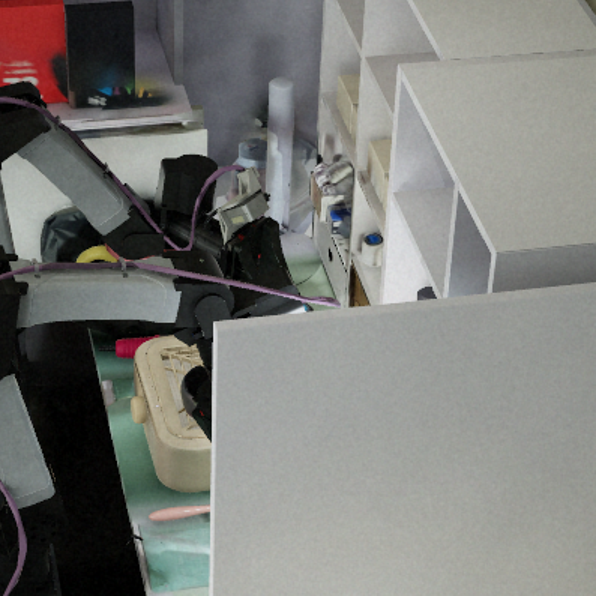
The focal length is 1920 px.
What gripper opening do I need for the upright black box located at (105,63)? 9 centimeters
